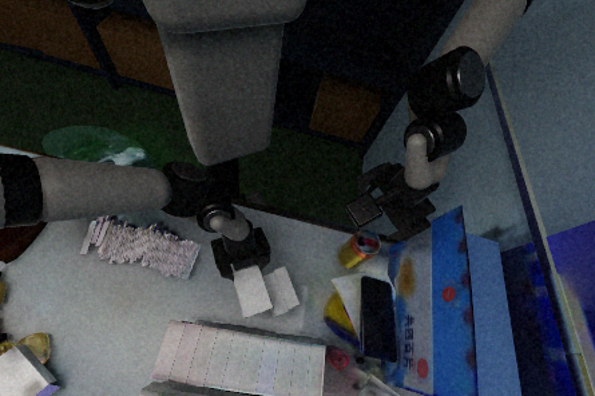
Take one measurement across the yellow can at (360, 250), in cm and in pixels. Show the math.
Real span ≈ 6.4 cm
Endpoints: (349, 238), (369, 259)
Span in the image = √((369 − 349)² + (259 − 238)²) = 29 px
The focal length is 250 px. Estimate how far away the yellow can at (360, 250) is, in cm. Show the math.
Depth = focal length × real span / span in the image = 250 × 6.4 / 29 = 55.2 cm
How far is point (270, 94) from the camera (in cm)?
45.0
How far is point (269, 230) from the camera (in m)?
0.662
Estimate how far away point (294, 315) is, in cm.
57.9
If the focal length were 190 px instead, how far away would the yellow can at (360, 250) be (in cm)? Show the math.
Depth = focal length × real span / span in the image = 190 × 6.4 / 29 = 41.9 cm
